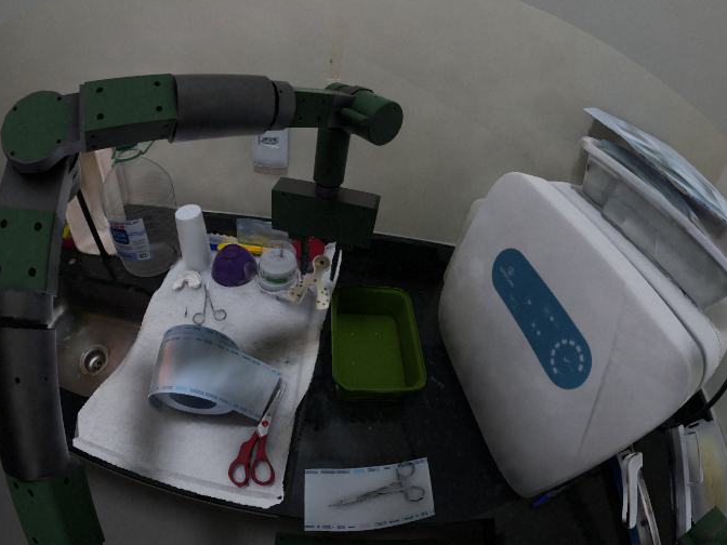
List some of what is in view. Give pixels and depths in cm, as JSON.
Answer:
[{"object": "white blue pouch roll", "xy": [216, 375], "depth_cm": 42.7}, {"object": "clear water jug", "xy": [131, 221], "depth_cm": 55.4}, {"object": "white sterilizer", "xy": [602, 375], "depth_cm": 26.9}, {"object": "cream y-shaped holder", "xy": [315, 278], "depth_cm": 55.2}, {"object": "green plastic box", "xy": [365, 322], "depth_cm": 66.4}]

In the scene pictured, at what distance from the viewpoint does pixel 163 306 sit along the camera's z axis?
626 millimetres

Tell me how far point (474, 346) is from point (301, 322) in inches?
13.75

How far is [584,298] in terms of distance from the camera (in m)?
0.302

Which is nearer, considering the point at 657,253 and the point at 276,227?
the point at 657,253

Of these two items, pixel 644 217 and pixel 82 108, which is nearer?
pixel 82 108

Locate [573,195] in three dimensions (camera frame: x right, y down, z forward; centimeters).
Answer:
(30.3, -11.3, 40.9)

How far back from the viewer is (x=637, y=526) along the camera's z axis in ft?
1.126

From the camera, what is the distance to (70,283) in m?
0.655

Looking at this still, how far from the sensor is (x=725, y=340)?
0.244m

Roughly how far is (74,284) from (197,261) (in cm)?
40.2

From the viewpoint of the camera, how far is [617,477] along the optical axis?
1.445 feet

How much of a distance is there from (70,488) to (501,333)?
501 millimetres

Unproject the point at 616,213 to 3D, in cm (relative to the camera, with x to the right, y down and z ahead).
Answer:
(33.8, -8.1, 35.5)

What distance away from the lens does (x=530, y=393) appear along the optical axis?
357 millimetres

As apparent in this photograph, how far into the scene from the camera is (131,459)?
0.388 metres

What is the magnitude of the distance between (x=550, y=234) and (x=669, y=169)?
235mm

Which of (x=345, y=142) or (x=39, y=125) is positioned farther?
(x=345, y=142)
